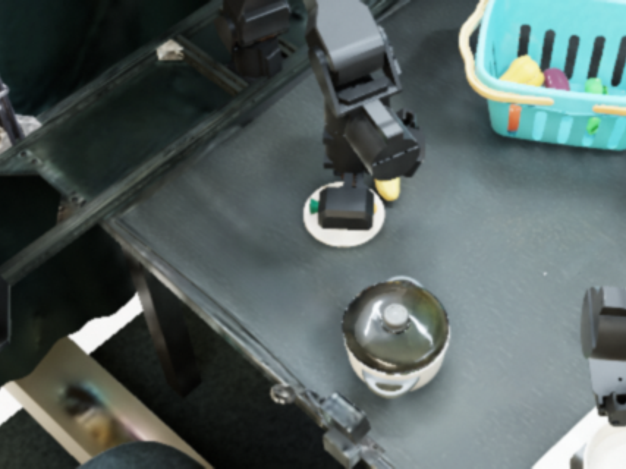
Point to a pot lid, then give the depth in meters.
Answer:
[371, 333], 1.106 meters

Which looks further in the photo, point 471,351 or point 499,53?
point 499,53

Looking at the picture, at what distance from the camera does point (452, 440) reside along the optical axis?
1103mm

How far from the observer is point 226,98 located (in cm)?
141.5

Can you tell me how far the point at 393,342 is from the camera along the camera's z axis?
1.098 meters

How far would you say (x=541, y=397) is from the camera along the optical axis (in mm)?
1128

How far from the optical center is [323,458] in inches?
75.29

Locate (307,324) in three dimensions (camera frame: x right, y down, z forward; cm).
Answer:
(-0.7, 10.4, 119.6)

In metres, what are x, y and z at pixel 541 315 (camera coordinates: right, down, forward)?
(0.262, 0.093, 1.189)

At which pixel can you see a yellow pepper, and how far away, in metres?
(525,71), 1.344 metres

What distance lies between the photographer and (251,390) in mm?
2001

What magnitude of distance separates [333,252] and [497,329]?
21.7cm

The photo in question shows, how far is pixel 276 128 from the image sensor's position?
1.377 meters

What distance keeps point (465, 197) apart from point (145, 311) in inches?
27.93

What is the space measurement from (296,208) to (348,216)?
17.2 cm

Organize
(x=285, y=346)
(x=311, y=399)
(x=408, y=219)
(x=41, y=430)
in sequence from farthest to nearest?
(x=41, y=430), (x=408, y=219), (x=285, y=346), (x=311, y=399)

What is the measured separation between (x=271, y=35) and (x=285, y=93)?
0.316 ft

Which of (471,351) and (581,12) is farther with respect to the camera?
(581,12)

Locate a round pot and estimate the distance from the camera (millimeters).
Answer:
(408, 383), 1092 millimeters

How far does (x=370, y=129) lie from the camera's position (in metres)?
1.058
